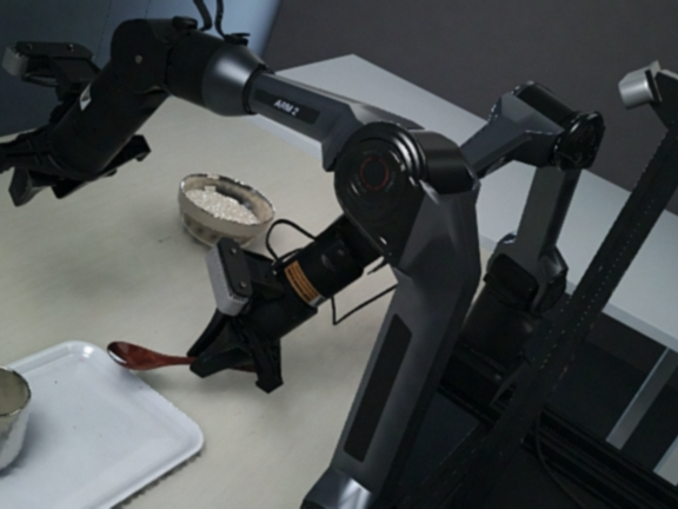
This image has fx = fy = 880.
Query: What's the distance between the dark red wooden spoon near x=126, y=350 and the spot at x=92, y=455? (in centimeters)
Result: 11.7cm
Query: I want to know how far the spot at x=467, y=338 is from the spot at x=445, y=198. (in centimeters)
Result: 66.5cm
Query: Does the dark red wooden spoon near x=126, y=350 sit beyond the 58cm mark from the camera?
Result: yes
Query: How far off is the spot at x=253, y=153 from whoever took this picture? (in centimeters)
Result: 162.1cm
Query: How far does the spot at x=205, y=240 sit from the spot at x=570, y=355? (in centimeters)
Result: 56.4cm
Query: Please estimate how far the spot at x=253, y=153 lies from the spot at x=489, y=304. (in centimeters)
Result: 61.4cm
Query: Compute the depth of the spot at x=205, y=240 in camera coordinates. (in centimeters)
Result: 123.1cm
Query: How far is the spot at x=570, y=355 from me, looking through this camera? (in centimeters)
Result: 86.7cm
